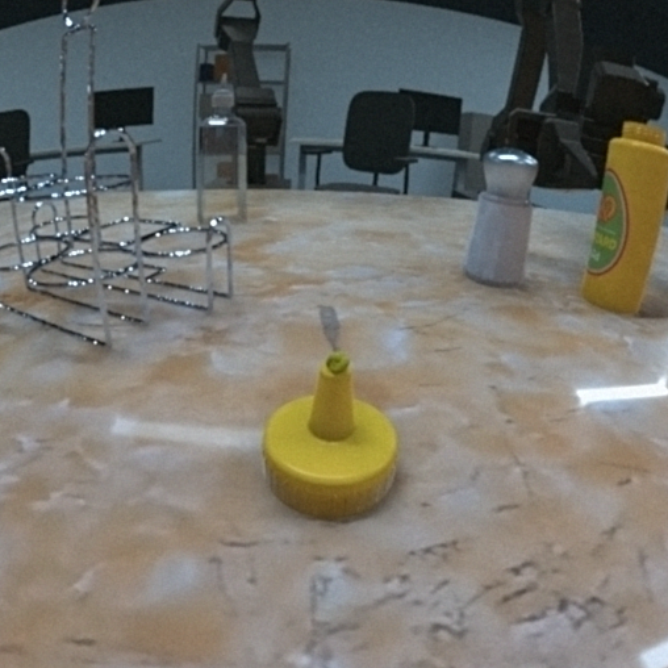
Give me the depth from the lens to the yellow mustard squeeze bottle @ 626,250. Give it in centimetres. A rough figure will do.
22 cm from the camera.
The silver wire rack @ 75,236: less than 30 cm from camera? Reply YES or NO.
YES
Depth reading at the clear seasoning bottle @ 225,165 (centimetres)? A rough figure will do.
Depth: 36 cm.
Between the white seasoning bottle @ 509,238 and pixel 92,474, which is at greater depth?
The white seasoning bottle @ 509,238 is farther.
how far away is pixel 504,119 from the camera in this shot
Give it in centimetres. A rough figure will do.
About 59 cm from the camera.
